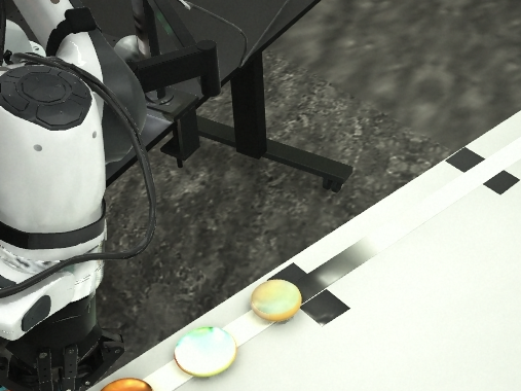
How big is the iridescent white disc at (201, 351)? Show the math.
Physical span ≈ 7.1 cm
Endpoints: (174, 351), (236, 351)
Span in the image = 236 - 174 = 62 px
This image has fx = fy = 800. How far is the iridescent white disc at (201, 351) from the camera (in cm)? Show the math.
Distance = focal length × physical span / span in the image = 800 × 7.1 / 62 = 91.6 cm
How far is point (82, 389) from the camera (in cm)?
184.6
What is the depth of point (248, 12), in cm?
162.4
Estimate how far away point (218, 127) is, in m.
2.437
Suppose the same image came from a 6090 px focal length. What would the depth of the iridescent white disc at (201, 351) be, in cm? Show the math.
Distance = focal length × physical span / span in the image = 6090 × 7.1 / 62 = 697.4 cm
